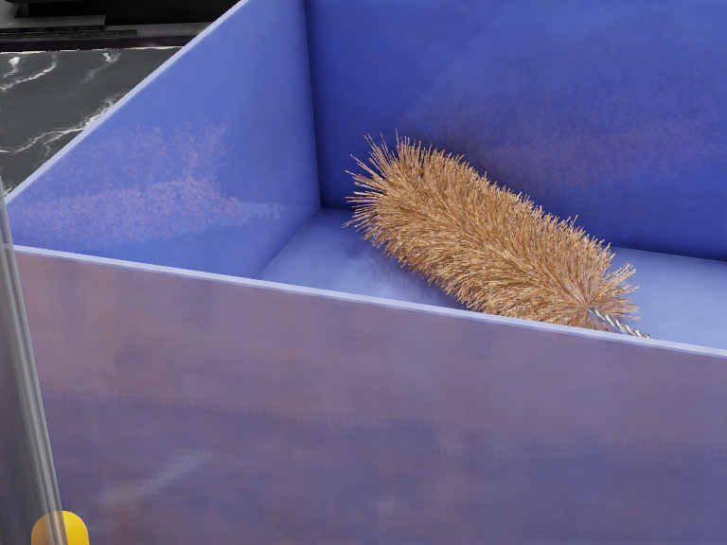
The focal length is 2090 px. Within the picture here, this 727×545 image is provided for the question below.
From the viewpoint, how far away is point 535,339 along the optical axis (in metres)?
0.36

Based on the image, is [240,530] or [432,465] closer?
[432,465]

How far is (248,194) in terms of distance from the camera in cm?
52.3

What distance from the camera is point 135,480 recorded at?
41.5 centimetres

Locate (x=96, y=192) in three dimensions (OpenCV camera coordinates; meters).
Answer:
(-0.058, -0.017, 0.451)

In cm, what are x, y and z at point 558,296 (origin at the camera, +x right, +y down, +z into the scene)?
(4.4, 0.5, 47.5)

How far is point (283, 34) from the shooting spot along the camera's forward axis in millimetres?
530

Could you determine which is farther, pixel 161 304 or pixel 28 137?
pixel 28 137

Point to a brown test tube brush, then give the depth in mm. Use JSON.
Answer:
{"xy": [547, 292], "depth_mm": 482}

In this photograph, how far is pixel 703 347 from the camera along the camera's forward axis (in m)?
0.35

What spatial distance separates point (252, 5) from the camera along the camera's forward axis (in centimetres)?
51.1

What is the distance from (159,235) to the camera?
481 millimetres

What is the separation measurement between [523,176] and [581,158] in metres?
0.02

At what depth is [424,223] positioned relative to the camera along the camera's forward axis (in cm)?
51.5

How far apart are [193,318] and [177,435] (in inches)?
1.10

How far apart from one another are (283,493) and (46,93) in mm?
281

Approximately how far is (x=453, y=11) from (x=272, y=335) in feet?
0.54

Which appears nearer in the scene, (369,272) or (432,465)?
(432,465)
